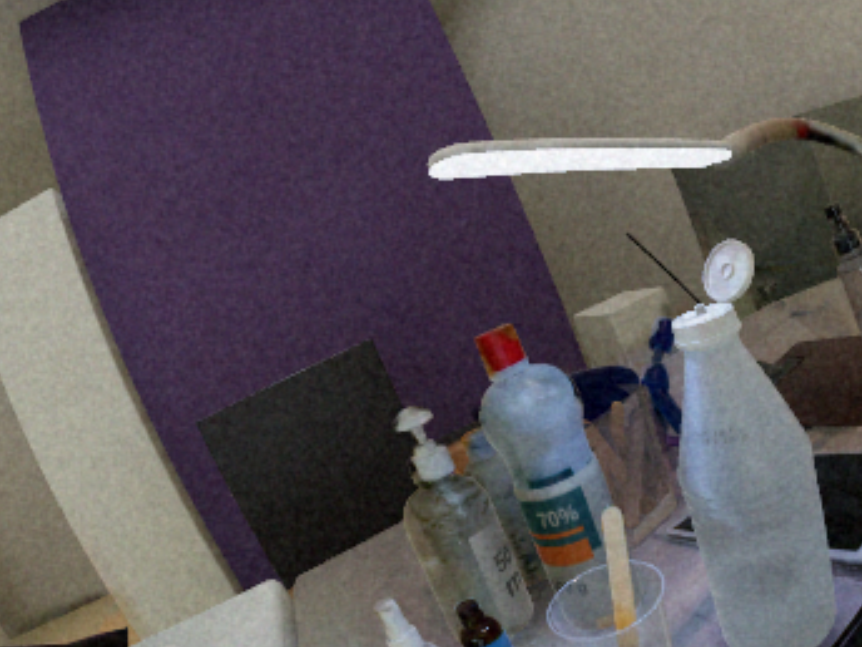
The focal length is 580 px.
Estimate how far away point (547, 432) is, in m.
0.40
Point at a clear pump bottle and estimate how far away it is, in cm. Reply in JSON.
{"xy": [442, 520], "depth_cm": 45.8}
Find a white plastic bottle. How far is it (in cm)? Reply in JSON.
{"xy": [730, 435], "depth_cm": 27.3}
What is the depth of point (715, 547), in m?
0.29
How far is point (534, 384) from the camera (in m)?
0.40
